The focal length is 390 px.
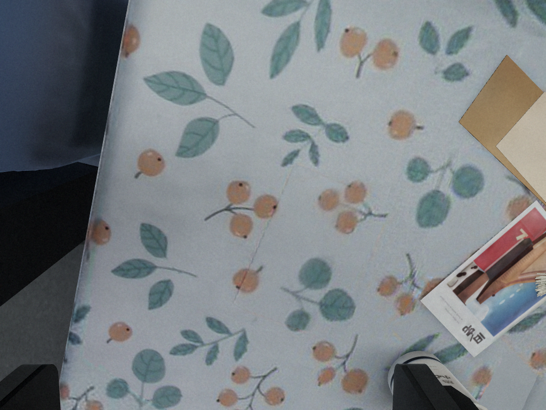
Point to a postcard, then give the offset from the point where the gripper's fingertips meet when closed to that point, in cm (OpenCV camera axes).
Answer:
(499, 276), offset (23.0, 2.0, 27.1)

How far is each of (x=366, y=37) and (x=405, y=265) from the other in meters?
0.206

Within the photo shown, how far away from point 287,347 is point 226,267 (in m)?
0.103

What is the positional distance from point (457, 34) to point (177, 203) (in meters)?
0.275

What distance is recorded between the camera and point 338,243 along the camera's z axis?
361mm

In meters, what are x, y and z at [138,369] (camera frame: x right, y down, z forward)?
(-0.130, 0.159, 0.379)

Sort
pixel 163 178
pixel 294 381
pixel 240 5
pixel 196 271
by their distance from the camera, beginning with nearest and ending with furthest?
pixel 240 5, pixel 163 178, pixel 196 271, pixel 294 381

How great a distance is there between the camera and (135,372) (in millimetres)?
380

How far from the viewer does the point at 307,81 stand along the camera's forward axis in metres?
0.326

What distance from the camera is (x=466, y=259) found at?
0.372 metres

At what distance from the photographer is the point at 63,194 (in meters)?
0.613

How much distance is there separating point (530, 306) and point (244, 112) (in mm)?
335

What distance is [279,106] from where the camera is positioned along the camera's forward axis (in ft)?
1.080

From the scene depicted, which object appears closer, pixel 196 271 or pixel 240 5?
pixel 240 5

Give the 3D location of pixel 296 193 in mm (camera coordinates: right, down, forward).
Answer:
(21, -10, 348)

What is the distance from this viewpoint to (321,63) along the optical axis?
323 mm

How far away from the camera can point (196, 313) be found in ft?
1.212
